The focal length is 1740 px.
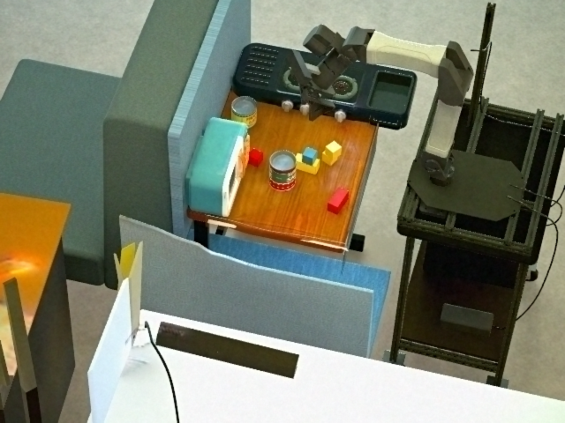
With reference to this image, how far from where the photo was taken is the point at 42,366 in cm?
441.5

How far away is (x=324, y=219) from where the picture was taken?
431.3 cm

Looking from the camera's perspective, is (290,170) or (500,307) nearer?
(290,170)

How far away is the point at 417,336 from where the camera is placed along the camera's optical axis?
15.528 ft

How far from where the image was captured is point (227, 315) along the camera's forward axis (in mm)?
4321

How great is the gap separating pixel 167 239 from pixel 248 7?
792 mm

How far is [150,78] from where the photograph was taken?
164.79 inches

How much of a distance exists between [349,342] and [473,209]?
0.45 metres

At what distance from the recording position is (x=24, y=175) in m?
4.72

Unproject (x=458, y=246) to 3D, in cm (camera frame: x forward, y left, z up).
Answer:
(431.2, -43.5, -8.6)

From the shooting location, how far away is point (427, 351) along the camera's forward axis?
185.72 inches

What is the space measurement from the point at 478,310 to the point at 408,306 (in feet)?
0.64

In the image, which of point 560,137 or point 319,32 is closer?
point 319,32

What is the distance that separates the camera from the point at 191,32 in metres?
4.29

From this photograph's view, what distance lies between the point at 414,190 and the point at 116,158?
74.7 cm

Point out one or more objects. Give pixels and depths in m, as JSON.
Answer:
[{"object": "yellow block", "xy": [312, 170], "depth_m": 4.397}, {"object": "tomato sauce can", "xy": [286, 159], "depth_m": 4.340}, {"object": "long red block", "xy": [339, 193], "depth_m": 4.330}]

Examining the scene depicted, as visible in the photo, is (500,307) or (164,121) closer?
(164,121)

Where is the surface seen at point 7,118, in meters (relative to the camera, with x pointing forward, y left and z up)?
(4.856, 0.765, 0.259)
